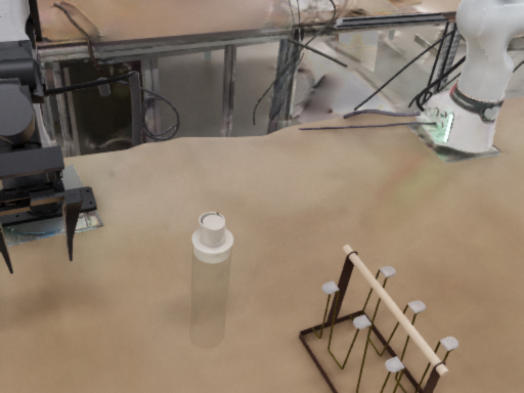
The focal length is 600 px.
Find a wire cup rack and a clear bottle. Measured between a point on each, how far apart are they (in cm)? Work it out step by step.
Wire cup rack: pixel (430, 386), depth ≈ 80.8 cm
Clear bottle: pixel (204, 310), depth ≈ 91.6 cm
Gap in the image plane ≈ 32.6 cm
Depth gap = 91.6 - 80.8 = 10.8 cm
Straight-line distance = sqrt(gap in the image plane^2 + depth gap^2) = sqrt(32.6^2 + 10.8^2) = 34.3 cm
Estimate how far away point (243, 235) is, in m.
1.194
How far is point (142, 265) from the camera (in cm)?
110.8
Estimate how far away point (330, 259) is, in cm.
116.4
